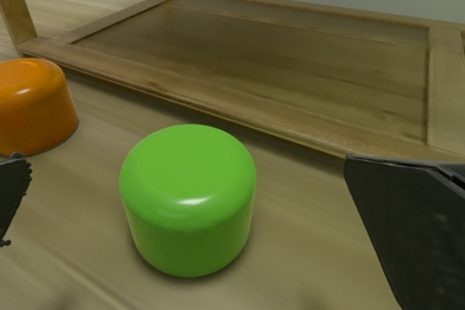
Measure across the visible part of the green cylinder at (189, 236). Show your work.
Real size ≈ 4.4 cm
Edge pixels: (133, 241), (248, 231)
Apparent size = √((248 - 133)² + (241 - 231)²) = 115 px
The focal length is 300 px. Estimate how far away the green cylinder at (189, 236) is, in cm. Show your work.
Depth = focal length · real size / apparent size = 300 · 4.4 / 115 = 11.5 cm
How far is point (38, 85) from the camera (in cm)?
15.6
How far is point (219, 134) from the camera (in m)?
0.12
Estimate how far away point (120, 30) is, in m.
0.27
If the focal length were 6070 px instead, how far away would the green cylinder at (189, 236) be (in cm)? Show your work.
Depth = focal length · real size / apparent size = 6070 · 4.4 / 115 = 232.2 cm
